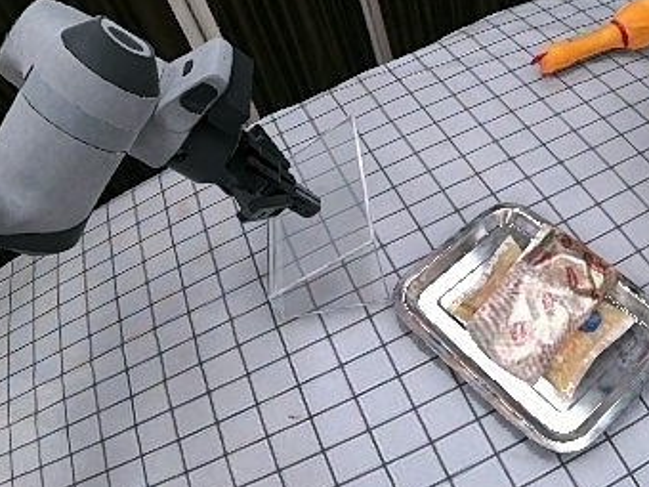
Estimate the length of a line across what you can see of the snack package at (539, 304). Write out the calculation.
Actual size ~ 8.4 cm
Edge pixels: (504, 276), (574, 331)
Size in the image = sqrt((574 - 504)**2 + (331 - 276)**2) = 89 px
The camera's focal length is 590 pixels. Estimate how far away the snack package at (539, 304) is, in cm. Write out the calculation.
Distance = focal length * actual size / size in the image = 590 * 8.4 / 89 = 55.7 cm
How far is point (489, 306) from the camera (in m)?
0.524
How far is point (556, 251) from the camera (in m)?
0.544
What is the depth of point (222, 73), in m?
0.448
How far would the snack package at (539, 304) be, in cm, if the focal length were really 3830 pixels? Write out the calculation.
Distance = focal length * actual size / size in the image = 3830 * 8.4 / 89 = 361.5 cm
